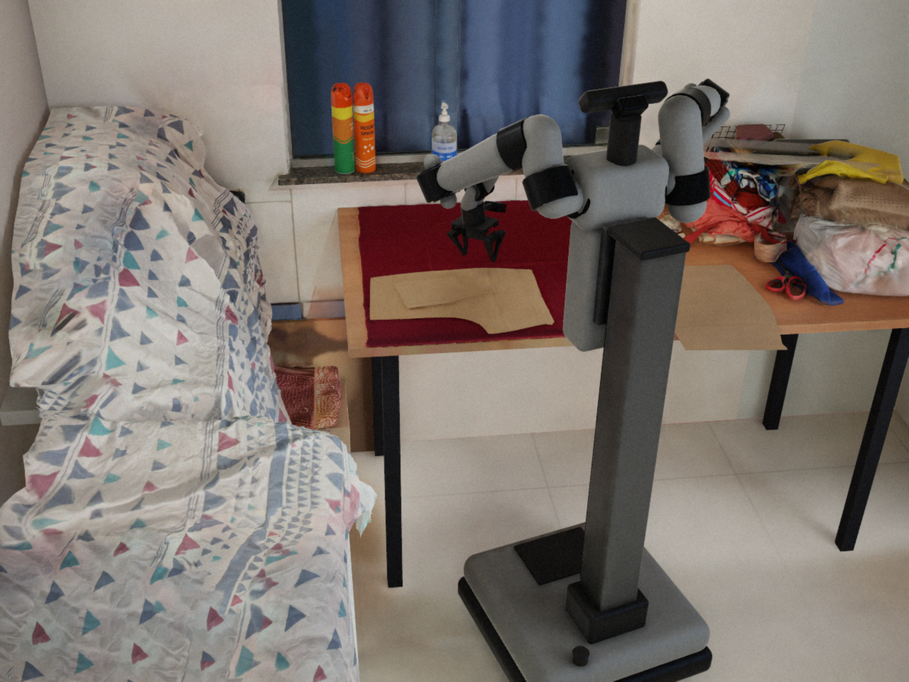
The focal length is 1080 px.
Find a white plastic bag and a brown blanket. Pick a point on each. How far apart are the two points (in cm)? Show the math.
White plastic bag: pixel (867, 255), depth ≈ 258.7 cm
Brown blanket: pixel (863, 201), depth ≈ 261.5 cm
Difference across the image ≈ 13.3 cm
Depth difference = 261.5 − 258.7 = 2.8 cm
Total distance = √(difference across the image² + depth difference²) = √(13.3² + 2.8²) = 13.6 cm
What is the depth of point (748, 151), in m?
2.895
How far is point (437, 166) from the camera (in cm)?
220.8
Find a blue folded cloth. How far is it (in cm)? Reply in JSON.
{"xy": [822, 295], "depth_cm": 260.9}
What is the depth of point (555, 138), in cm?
205.5
